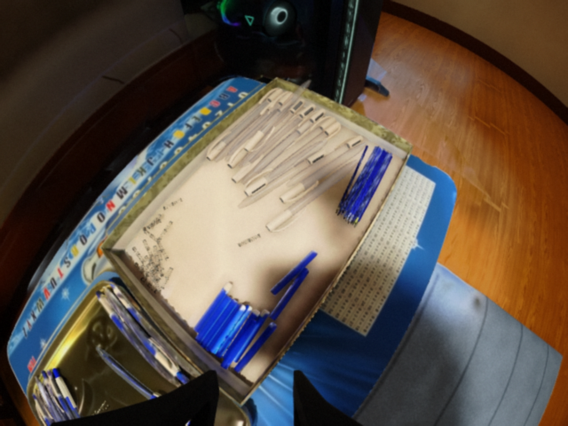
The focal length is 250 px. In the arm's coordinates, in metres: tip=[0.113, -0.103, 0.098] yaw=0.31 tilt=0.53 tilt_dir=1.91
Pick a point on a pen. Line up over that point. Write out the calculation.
Pen: pixel (176, 370)
Going straight down, the gripper lands at: (271, 355)
Gap right in the image ≈ -0.087 m
Gap up in the image ≈ -0.022 m
Image right, in the arm's axes = (cos(yaw), sin(yaw)) = (cos(0.31), sin(0.31)) = (0.952, 0.305)
Image up, in the arm's axes = (-sin(yaw), cos(yaw)) = (-0.305, 0.952)
Move = gap right × image right + gap up × image up = -0.087 × (0.952, 0.305) + (-0.022) × (-0.305, 0.952) = (-0.076, -0.047) m
Target = tip + move = (0.113, -0.103) + (-0.076, -0.047) = (0.037, -0.150) m
Distance to move = √((-0.076)² + (-0.047)²) = 0.089 m
Already lined up (within 0.02 m)? 0.089 ≥ 0.02, so no
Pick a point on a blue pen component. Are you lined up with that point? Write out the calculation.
Blue pen component: pixel (218, 313)
Going straight down, the gripper lands at: (271, 355)
Gap right in the image ≈ -0.048 m
Gap up in the image ≈ 0.036 m
Image right, in the arm's axes = (cos(yaw), sin(yaw)) = (cos(0.31), sin(0.31)) = (0.952, 0.305)
Image up, in the arm's axes = (-sin(yaw), cos(yaw)) = (-0.305, 0.952)
Move = gap right × image right + gap up × image up = -0.048 × (0.952, 0.305) + 0.036 × (-0.305, 0.952) = (-0.057, 0.020) m
Target = tip + move = (0.113, -0.103) + (-0.057, 0.020) = (0.056, -0.083) m
Distance to move = √((-0.057)² + 0.020²) = 0.060 m
Lined up (within 0.02 m)? 0.060 ≥ 0.02, so no
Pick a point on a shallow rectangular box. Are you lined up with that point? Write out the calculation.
Shallow rectangular box: pixel (193, 279)
Going straight down, the gripper lands at: (271, 355)
Gap right in the image ≈ -0.078 m
Gap up in the image ≈ 0.069 m
Image right, in the arm's axes = (cos(yaw), sin(yaw)) = (cos(0.31), sin(0.31)) = (0.952, 0.305)
Image up, in the arm's axes = (-sin(yaw), cos(yaw)) = (-0.305, 0.952)
Move = gap right × image right + gap up × image up = -0.078 × (0.952, 0.305) + 0.069 × (-0.305, 0.952) = (-0.095, 0.042) m
Target = tip + move = (0.113, -0.103) + (-0.095, 0.042) = (0.018, -0.061) m
Distance to move = √((-0.095)² + 0.042²) = 0.104 m
Lined up (within 0.02 m)? 0.104 ≥ 0.02, so no
